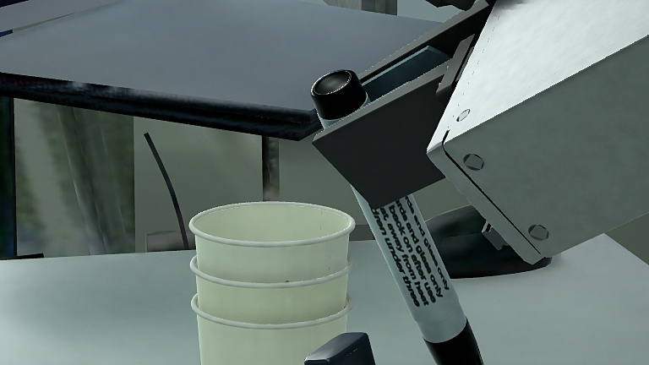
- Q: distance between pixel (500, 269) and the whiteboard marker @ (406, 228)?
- approximately 657 millimeters
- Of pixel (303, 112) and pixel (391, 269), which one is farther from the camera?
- pixel (303, 112)
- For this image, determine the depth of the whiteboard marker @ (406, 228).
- approximately 649 millimeters
